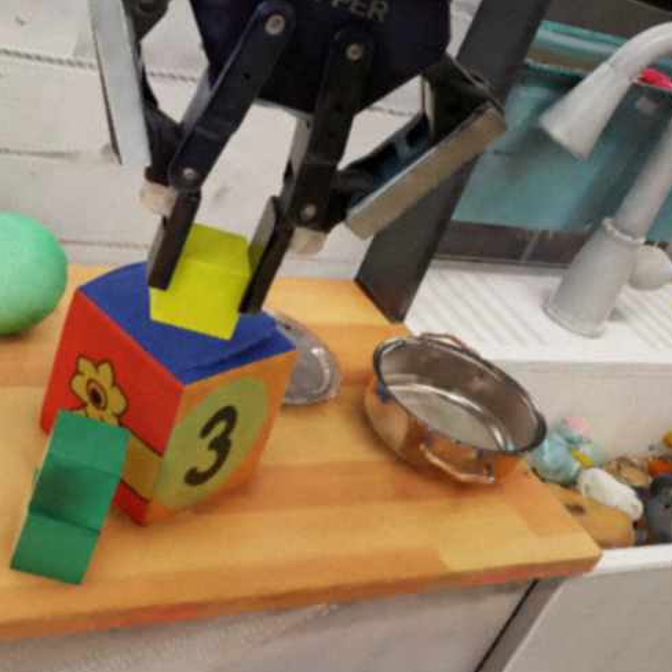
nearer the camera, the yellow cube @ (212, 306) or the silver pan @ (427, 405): the yellow cube
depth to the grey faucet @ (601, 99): 29 inches
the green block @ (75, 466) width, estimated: 1 inch
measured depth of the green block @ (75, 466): 18 inches
